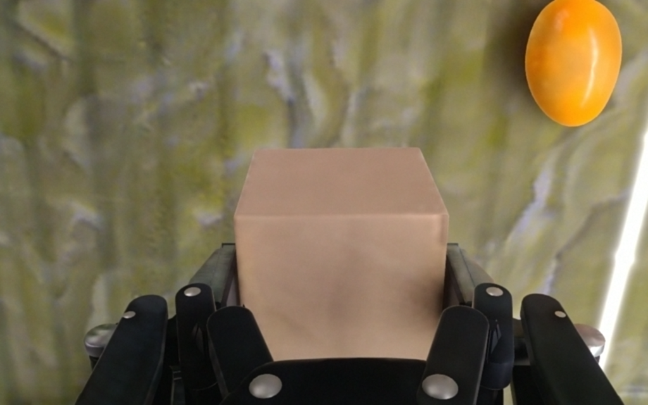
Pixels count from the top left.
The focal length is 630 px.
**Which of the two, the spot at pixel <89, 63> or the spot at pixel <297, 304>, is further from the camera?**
spot at pixel <89, 63>

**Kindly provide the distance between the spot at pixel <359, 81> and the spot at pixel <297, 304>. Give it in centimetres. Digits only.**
20.2

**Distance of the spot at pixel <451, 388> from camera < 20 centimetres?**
Yep

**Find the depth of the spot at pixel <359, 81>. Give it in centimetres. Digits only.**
36.2

